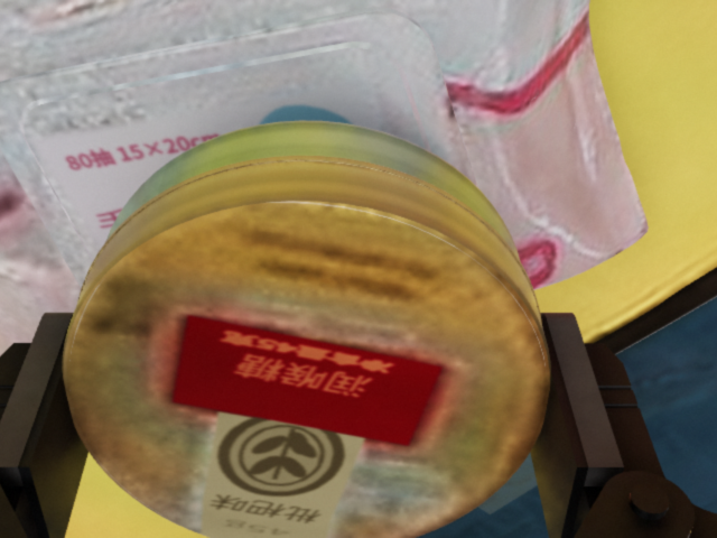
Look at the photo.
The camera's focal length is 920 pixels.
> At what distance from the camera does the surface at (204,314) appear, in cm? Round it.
About 14 cm from the camera.
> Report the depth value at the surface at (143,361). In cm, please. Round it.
Maybe 14 cm.
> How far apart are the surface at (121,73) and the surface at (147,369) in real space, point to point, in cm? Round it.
6 cm or so.
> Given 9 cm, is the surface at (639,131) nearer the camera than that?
No.
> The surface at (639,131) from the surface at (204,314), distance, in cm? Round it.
Estimated: 12 cm.
